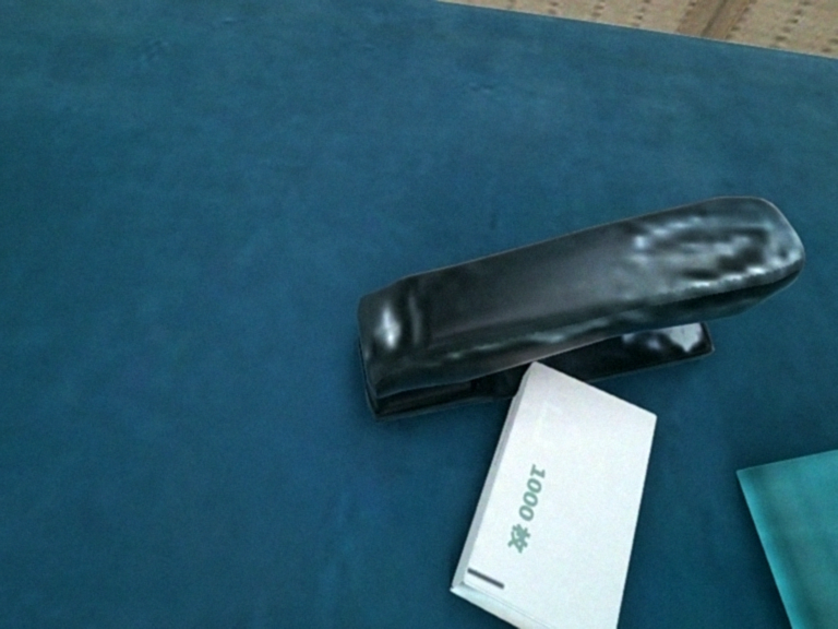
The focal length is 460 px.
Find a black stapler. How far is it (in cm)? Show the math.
Position in the image: (512, 312)
Edge pixels: (360, 361), (805, 255)
Size in the image = sqrt((805 - 360)^2 + (361 - 255)^2) = 457 px
True size: about 10.9 cm
Depth = focal length * true size / size in the image = 460 * 10.9 / 457 = 11.0 cm
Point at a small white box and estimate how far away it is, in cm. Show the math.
Position in the image: (530, 507)
Edge pixels: (485, 481), (634, 530)
Size in the image = sqrt((634 - 485)^2 + (530 - 481)^2) = 157 px
True size: about 3.9 cm
Depth = focal length * true size / size in the image = 460 * 3.9 / 157 = 11.4 cm
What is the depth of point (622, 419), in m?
0.131
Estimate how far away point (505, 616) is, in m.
0.114
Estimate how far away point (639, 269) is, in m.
0.110
